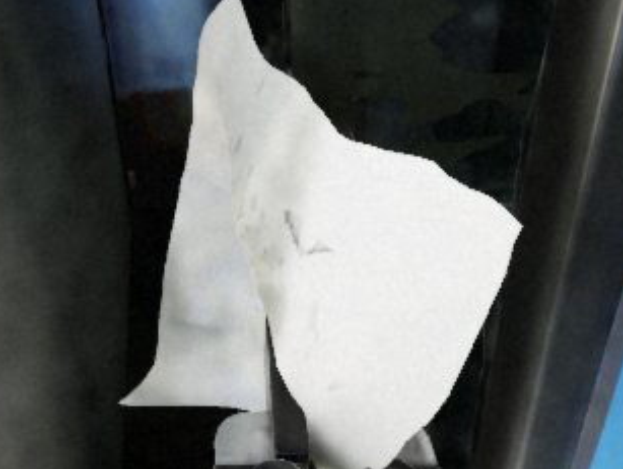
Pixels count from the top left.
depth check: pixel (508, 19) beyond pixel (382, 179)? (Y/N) Y
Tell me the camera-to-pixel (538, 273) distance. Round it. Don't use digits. fourteen centimetres
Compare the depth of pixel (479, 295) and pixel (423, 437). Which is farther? pixel (423, 437)
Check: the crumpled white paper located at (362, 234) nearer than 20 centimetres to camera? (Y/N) Y
